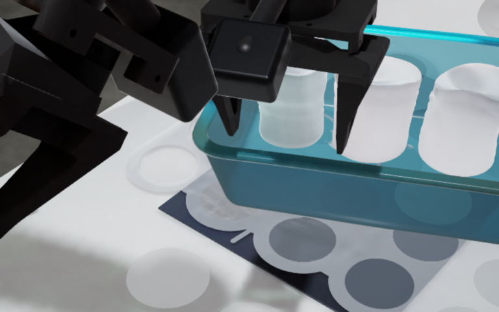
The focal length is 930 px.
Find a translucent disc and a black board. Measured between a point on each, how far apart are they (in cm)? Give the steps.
Translucent disc: pixel (171, 280), depth ≈ 69.1 cm
Black board: pixel (303, 282), depth ≈ 69.1 cm
Offset across the image ≈ 9.8 cm
Depth offset = 69.1 − 69.1 = 0.0 cm
Straight-line distance = √(offset across the image² + depth offset²) = √(9.8² + 0.0²) = 9.8 cm
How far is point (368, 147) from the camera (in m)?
0.79
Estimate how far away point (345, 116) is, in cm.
59.9
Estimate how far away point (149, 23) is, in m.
0.35
